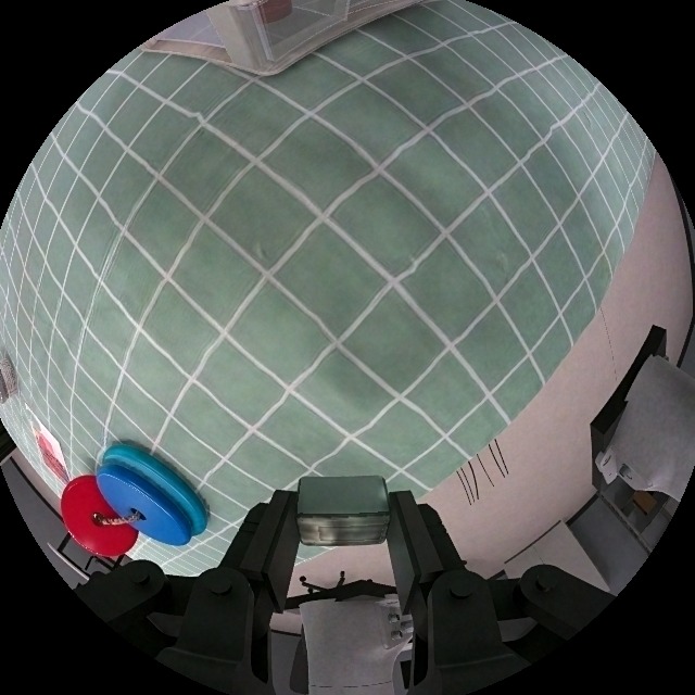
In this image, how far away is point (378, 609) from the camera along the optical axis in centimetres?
20.3

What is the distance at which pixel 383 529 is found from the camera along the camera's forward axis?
0.07m

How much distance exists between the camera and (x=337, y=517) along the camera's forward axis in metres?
0.06

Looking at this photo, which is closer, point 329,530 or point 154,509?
point 329,530

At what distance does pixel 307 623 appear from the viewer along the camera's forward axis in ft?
0.64

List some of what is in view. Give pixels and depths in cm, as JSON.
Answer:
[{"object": "blue disc", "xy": [125, 490], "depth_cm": 12.5}, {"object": "teal disc", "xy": [118, 451], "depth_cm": 13.1}, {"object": "grey-green block", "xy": [369, 504], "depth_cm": 6.8}]

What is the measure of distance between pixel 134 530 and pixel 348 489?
0.28m

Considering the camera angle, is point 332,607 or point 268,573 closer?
point 268,573

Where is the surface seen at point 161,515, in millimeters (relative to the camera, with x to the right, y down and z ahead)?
(-151, 136, 133)

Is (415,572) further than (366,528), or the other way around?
(366,528)

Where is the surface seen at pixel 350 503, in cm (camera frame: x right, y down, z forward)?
(0.1, 4.9, 6.9)

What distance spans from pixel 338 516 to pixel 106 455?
217mm

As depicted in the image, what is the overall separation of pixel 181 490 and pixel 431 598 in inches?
7.69

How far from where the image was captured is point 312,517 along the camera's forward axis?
0.209 ft

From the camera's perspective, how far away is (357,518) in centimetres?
6.5

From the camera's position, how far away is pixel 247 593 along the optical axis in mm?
29

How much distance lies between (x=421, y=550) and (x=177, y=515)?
0.20m

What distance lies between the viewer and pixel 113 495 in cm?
12.9
